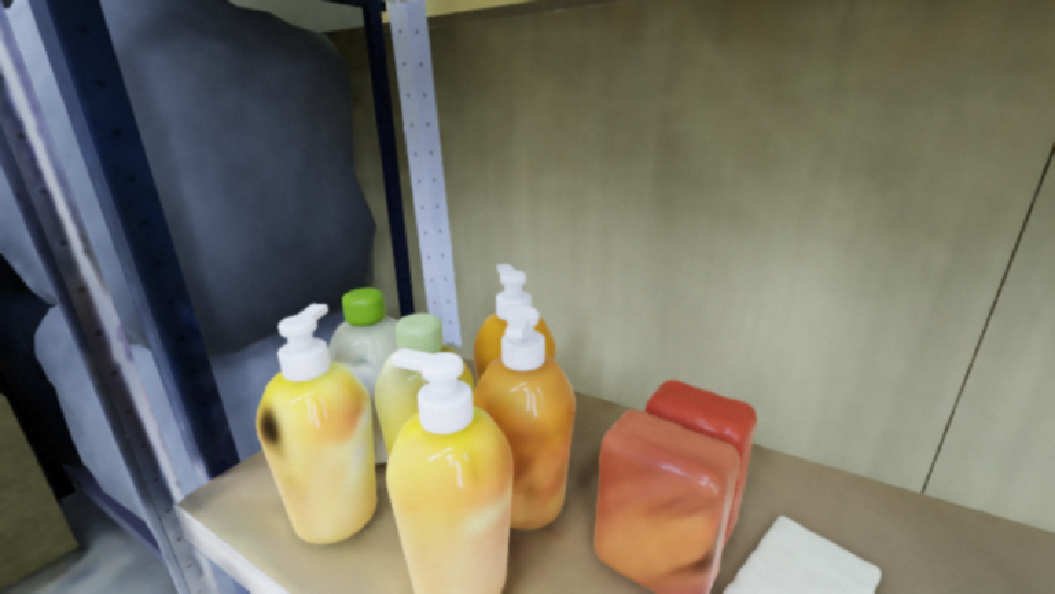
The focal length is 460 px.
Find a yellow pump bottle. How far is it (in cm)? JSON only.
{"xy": [324, 395], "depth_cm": 36.2}
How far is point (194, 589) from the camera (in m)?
0.482
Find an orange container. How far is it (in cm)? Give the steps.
Pixel: (666, 546)
Edge pixels: (645, 587), (676, 425)
Size in the image = sqrt((676 - 645)^2 + (587 - 425)^2) = 165 px
Actual size ≈ 12.8 cm
Depth = focal length * actual size / size in the image = 460 * 12.8 / 165 = 35.7 cm
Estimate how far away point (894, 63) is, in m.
0.392
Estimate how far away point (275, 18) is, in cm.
54.4
